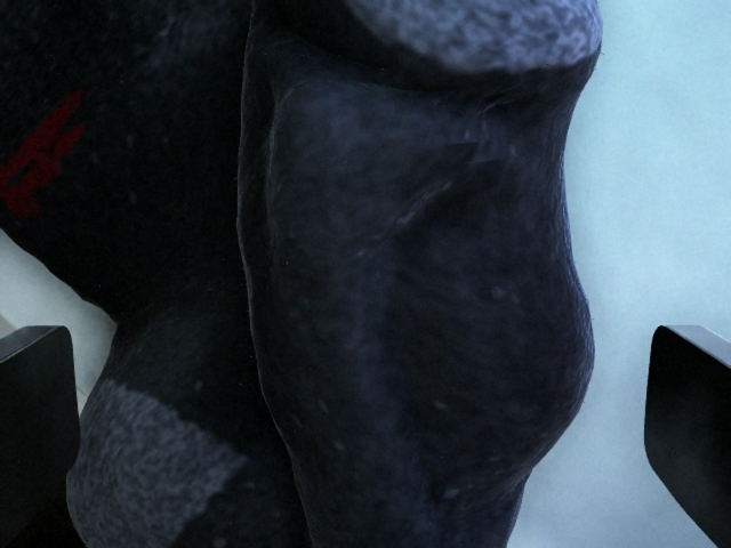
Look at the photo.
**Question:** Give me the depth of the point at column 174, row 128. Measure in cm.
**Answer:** 12.1 cm

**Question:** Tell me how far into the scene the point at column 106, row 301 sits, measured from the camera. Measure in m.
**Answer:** 0.136 m

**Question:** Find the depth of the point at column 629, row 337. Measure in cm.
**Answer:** 14.8 cm

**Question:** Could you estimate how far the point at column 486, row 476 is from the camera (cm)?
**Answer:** 10.7 cm

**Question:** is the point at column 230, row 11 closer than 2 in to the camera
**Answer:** no

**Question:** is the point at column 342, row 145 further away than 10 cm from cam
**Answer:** no

